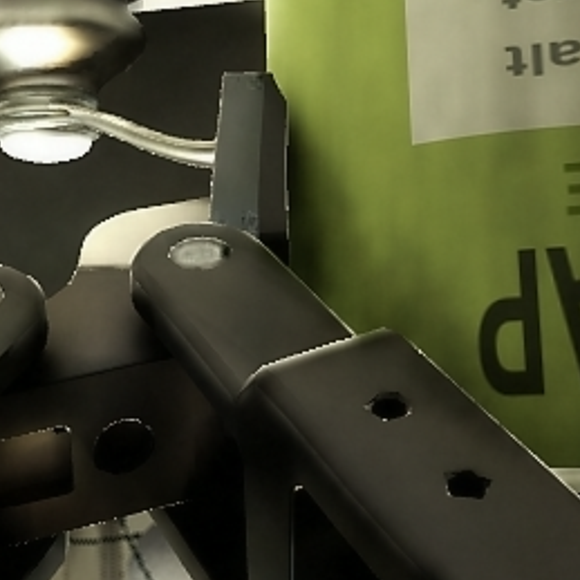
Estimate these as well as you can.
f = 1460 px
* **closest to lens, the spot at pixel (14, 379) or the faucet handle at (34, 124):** spot at pixel (14, 379)
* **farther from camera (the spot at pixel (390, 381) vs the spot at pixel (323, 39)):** spot at pixel (323, 39)
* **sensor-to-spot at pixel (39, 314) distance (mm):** 115
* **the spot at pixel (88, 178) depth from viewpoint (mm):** 482
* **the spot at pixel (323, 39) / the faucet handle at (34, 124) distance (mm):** 278
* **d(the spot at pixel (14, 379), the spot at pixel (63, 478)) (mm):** 13
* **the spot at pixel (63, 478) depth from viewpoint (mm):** 123
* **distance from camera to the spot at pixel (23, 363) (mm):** 114
